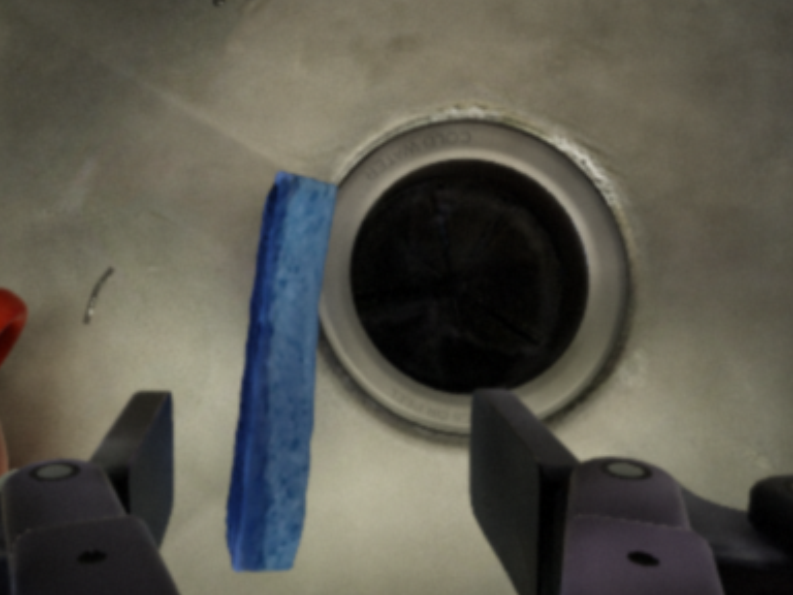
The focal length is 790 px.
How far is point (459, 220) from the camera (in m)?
0.324
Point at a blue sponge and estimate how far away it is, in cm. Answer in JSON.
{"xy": [283, 399], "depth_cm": 21.3}
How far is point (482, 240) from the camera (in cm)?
32.4
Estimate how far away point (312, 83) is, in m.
0.298
